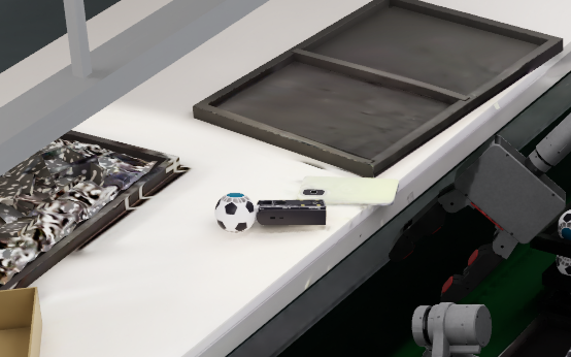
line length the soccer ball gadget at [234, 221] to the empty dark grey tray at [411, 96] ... 1.8ft
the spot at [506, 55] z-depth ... 12.9ft
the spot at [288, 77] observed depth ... 12.8ft
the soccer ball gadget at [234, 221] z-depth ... 11.2ft
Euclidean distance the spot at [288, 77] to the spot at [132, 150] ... 1.2ft
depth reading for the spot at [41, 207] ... 11.4ft
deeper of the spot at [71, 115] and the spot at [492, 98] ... The spot at [492, 98]
